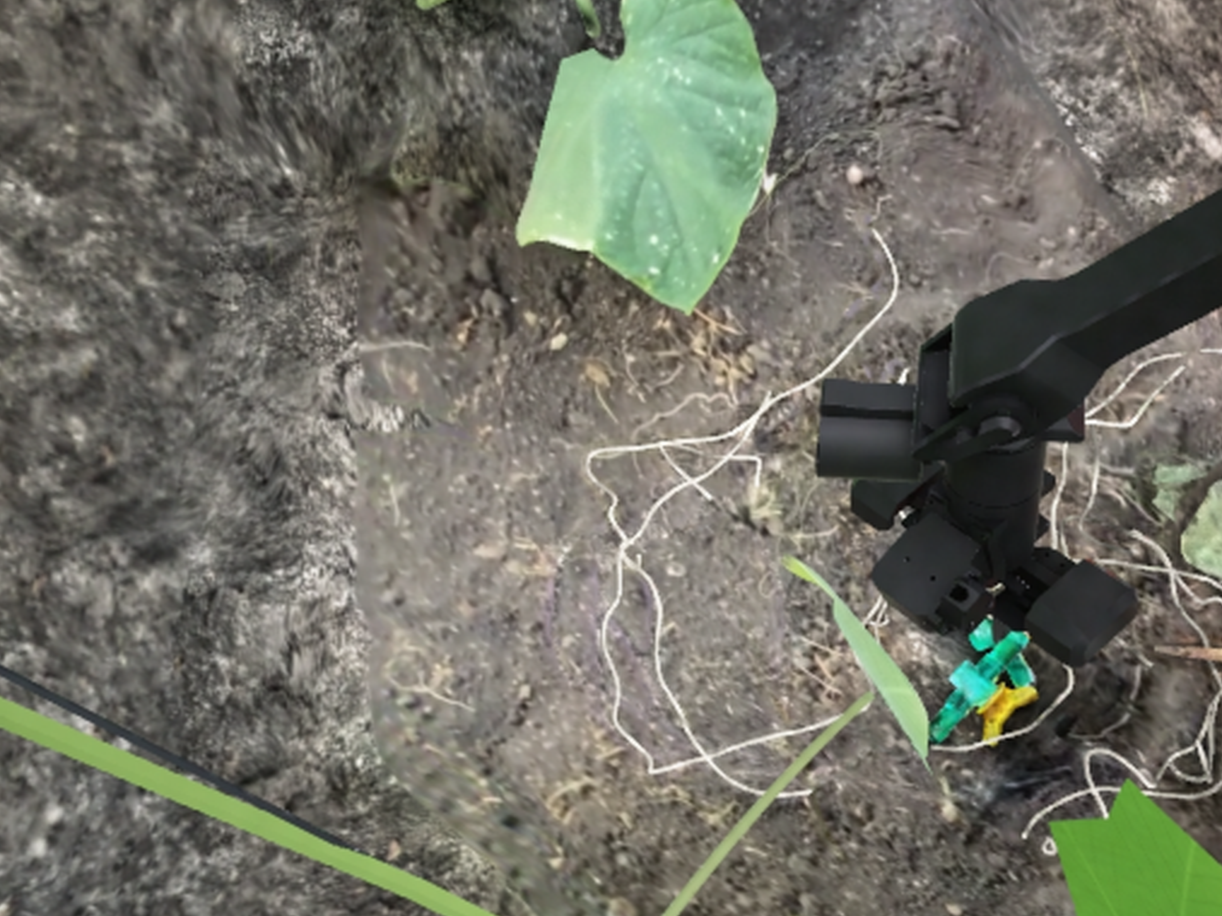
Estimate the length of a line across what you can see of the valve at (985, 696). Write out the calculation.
Physical size ≈ 4.9 cm
Edge pixels: (959, 667), (1006, 718)
Size in pixels = √((1006 − 959)² + (718 − 667)²) = 69 px
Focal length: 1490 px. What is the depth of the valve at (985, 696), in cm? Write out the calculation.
Depth = focal length × physical size / size in pixels = 1490 × 4.9 / 69 = 105.8 cm
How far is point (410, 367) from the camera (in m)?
1.260
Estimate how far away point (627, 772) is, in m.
1.099
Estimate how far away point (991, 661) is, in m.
1.057
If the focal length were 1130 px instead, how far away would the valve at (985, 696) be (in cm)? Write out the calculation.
Depth = focal length × physical size / size in pixels = 1130 × 4.9 / 69 = 80.2 cm
